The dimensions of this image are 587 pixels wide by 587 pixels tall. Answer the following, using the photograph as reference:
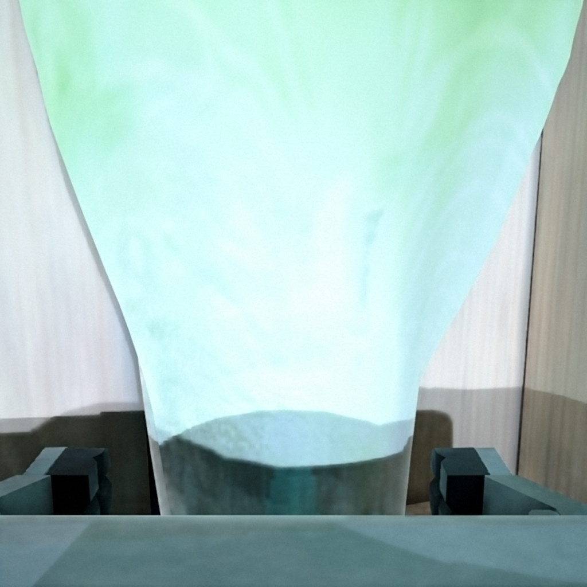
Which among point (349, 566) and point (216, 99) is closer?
point (349, 566)

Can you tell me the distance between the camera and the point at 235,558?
107mm

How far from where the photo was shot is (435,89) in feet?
0.47

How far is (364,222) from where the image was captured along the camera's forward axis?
144 mm

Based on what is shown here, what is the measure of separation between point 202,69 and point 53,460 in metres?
0.09

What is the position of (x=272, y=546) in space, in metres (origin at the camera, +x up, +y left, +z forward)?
(-0.040, 0.003, 0.110)

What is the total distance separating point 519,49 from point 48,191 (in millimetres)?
128

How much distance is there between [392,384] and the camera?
0.544 feet

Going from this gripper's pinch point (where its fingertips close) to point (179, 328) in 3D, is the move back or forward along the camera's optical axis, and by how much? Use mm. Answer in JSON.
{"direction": "back", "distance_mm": 22}

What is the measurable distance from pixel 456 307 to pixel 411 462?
3.63 inches

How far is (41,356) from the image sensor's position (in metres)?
0.20

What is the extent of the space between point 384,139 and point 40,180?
104 millimetres

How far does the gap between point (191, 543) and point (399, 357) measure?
73 millimetres

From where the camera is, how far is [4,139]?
19.0 centimetres

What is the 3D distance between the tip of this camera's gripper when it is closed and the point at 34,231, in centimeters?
9.4

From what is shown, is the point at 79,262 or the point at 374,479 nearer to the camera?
the point at 374,479

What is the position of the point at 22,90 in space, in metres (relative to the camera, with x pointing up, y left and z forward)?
(0.055, 0.073, 0.189)

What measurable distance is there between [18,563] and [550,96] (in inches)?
5.90

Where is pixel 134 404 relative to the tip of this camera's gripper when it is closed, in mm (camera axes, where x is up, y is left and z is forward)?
(10, 43, 42)

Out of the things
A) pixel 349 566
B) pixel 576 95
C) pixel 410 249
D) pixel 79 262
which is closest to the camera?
pixel 349 566

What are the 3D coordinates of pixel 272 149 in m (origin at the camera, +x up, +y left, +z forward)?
(0.027, 0.004, 0.133)

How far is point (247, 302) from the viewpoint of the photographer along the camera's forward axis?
14.5 cm

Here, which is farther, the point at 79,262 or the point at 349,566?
the point at 79,262

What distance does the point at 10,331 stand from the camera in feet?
0.66

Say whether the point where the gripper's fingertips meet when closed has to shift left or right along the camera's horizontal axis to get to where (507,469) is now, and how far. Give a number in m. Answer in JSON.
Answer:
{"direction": "right", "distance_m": 0.053}

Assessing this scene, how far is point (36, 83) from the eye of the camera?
0.19 meters

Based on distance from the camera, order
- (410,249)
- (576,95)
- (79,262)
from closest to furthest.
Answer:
(410,249) < (79,262) < (576,95)
